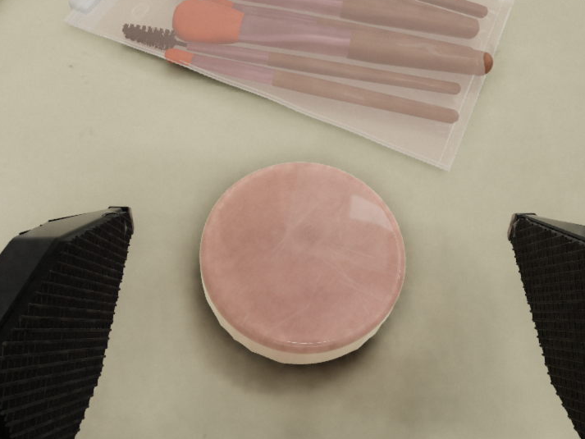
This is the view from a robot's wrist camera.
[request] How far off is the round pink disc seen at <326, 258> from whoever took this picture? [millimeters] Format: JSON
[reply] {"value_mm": 137}
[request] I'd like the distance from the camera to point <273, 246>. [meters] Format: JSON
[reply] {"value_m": 0.138}
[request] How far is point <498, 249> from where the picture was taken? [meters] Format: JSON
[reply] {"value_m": 0.159}
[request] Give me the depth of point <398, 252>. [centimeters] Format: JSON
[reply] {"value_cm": 13.9}
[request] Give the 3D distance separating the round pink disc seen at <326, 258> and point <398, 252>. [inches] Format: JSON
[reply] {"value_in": 0.8}
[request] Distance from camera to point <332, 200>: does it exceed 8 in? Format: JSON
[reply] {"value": false}
